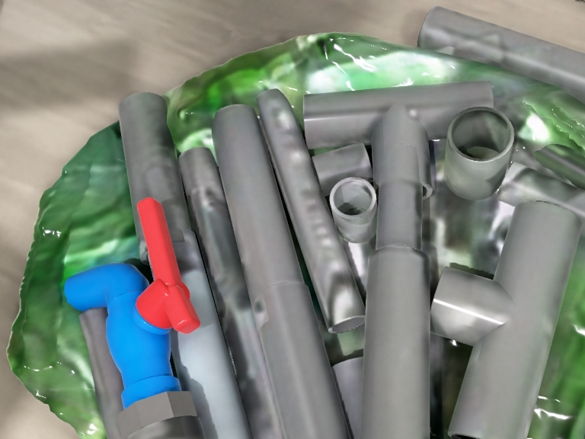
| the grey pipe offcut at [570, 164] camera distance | 14 in |
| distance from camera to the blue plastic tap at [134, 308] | 13 in |
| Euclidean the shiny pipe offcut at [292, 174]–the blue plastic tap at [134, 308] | 4 in |
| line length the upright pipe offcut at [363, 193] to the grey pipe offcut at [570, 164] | 4 in |
